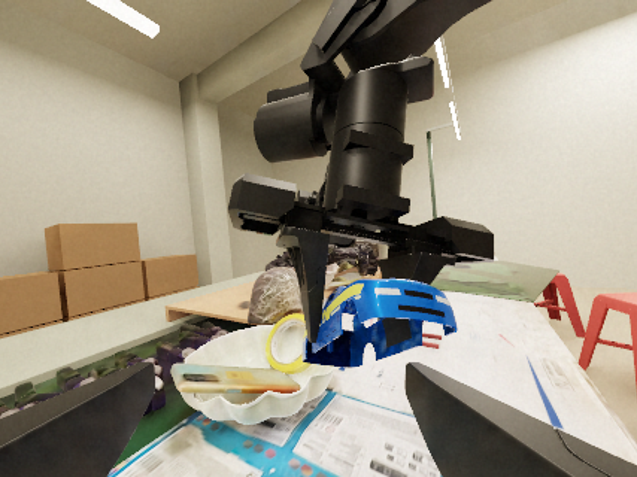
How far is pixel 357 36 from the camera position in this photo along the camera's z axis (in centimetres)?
18.7

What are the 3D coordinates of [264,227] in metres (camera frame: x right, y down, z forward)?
(-0.045, -0.009, 0.202)

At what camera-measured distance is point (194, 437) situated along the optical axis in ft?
0.931

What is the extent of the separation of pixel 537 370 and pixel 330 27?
511 millimetres

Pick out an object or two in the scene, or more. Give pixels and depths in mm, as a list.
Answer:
- light brown wooden platform [234,307]: 650 mm
- yellow tape roll [300,367]: 395 mm
- smartphone [245,379]: 314 mm

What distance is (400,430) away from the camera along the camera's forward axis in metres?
0.289

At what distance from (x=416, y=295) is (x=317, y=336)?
0.079 meters

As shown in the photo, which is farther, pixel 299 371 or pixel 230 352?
pixel 230 352

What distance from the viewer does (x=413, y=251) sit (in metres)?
0.188

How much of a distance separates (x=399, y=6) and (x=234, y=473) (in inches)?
16.36

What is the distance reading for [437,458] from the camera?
6.4cm

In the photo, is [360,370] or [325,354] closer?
[325,354]

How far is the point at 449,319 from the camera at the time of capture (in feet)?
0.378

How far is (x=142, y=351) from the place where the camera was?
22.26 inches

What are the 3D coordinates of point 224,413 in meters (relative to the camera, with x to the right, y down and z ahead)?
(-0.109, 0.200, 0.277)

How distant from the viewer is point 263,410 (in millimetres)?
272

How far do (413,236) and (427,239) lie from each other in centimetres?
1.2
